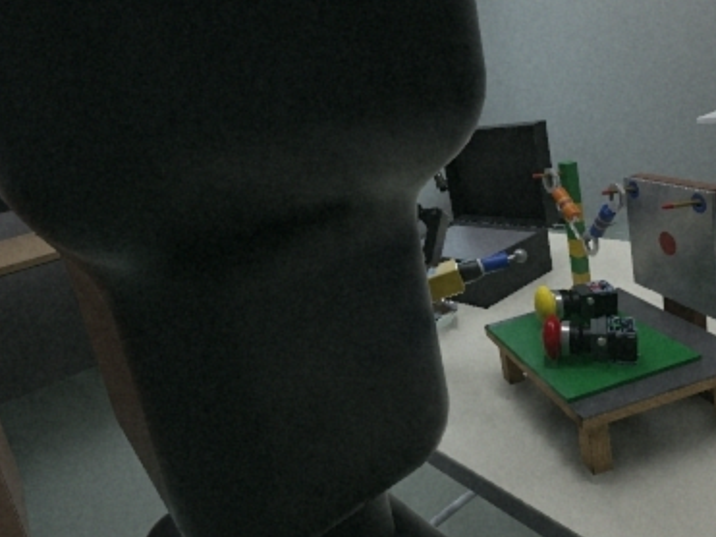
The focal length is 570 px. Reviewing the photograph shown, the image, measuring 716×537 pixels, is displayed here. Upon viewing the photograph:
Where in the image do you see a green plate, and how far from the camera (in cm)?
[568,385], 48.7 cm

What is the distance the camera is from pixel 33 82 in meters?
0.150

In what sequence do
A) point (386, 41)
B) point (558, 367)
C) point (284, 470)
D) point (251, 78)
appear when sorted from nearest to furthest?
point (251, 78) → point (386, 41) → point (284, 470) → point (558, 367)

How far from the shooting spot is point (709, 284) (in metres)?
0.500

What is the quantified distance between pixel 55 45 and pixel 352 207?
0.121 metres

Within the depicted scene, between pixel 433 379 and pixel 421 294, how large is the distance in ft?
0.149

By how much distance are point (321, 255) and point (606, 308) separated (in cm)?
42.9

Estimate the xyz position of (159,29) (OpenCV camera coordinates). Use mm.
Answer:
(-55, -66, 154)

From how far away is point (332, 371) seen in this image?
0.850 feet

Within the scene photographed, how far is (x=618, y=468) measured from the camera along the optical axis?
483mm

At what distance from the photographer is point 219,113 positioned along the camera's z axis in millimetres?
167

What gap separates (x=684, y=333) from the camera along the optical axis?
1.748 ft

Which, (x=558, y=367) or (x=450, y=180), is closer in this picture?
(x=558, y=367)

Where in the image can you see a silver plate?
(666, 261)

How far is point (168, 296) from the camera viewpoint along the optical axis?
0.219 m

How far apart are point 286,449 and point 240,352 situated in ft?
0.163

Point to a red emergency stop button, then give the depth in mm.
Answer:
(605, 342), 491 mm

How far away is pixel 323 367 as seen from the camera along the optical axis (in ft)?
0.840

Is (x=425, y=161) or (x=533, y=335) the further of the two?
(x=533, y=335)

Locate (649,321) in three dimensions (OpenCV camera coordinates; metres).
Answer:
(0.296, 0.053, 0.568)
